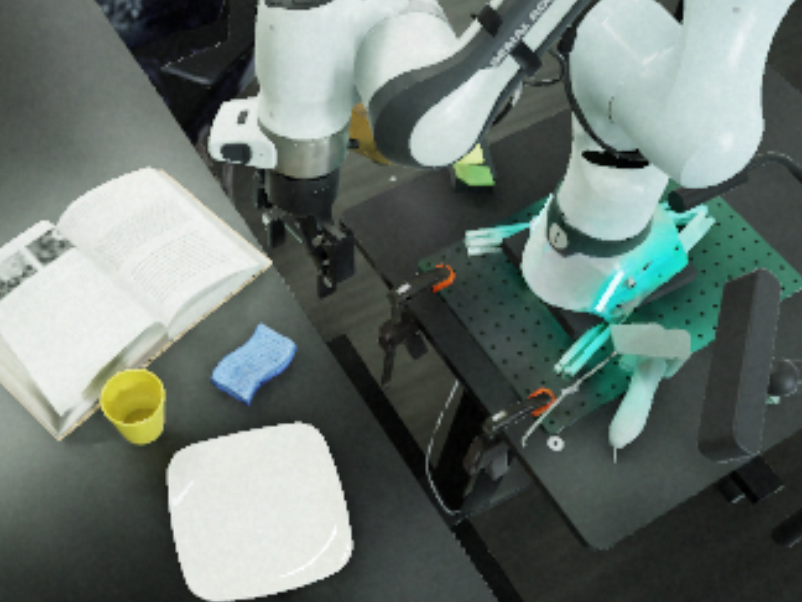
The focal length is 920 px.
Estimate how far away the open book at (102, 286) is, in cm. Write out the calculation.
True size ≈ 24.9 cm
Opposite edges: (47, 220), (158, 354)
Size in pixels = √((158 − 47)² + (354 − 220)²) = 174 px
Distance = focal length × true size ÷ size in pixels = 920 × 24.9 ÷ 174 = 131.7 cm
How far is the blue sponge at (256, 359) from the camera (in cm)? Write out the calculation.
True size ≈ 11.0 cm
Opposite edges: (227, 391), (281, 334)
Size in pixels = √((281 − 227)² + (391 − 334)²) = 79 px
Distance = focal length × true size ÷ size in pixels = 920 × 11.0 ÷ 79 = 128.1 cm
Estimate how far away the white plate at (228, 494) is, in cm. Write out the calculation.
True size ≈ 21.2 cm
Opposite edges: (173, 529), (343, 495)
Size in pixels = √((343 − 173)² + (529 − 495)²) = 173 px
Distance = focal length × true size ÷ size in pixels = 920 × 21.2 ÷ 173 = 112.7 cm
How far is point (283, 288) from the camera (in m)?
1.314
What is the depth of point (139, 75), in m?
1.521
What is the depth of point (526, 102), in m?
2.497
